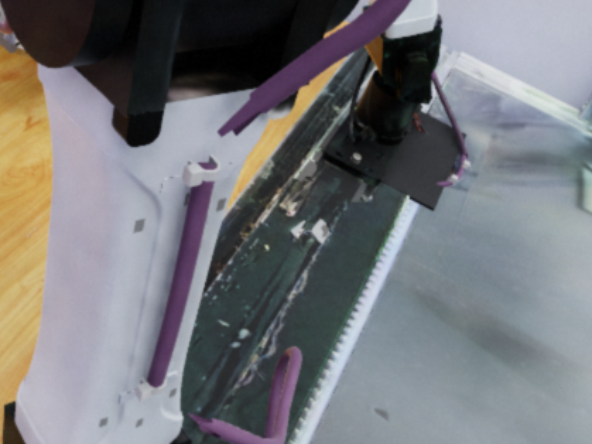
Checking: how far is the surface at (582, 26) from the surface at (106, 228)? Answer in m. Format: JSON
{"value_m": 0.977}
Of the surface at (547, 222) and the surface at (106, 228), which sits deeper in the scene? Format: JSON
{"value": "surface at (547, 222)"}
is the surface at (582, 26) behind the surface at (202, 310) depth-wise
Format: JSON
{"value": true}
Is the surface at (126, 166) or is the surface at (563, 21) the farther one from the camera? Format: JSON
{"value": "surface at (563, 21)"}
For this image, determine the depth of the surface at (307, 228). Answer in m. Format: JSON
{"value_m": 0.735}
